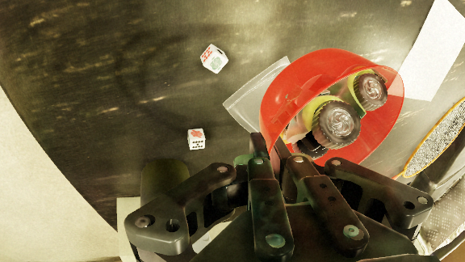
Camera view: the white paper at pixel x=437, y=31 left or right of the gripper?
Right

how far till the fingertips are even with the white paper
Approx. 135 mm

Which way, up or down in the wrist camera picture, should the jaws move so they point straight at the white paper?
Up

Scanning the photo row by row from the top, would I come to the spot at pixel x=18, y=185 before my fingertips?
No

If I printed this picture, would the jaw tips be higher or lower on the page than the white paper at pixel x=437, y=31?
Lower

